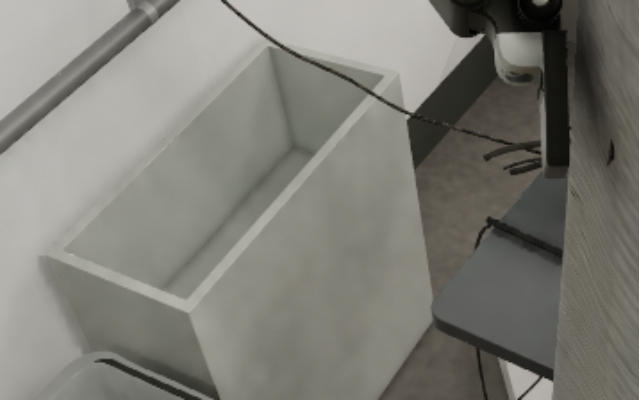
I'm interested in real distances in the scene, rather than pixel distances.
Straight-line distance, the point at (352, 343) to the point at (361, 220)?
26 centimeters.
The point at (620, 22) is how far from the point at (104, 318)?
167 centimeters.
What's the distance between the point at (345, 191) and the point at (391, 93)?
20 centimeters.
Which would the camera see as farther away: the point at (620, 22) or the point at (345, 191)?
The point at (345, 191).
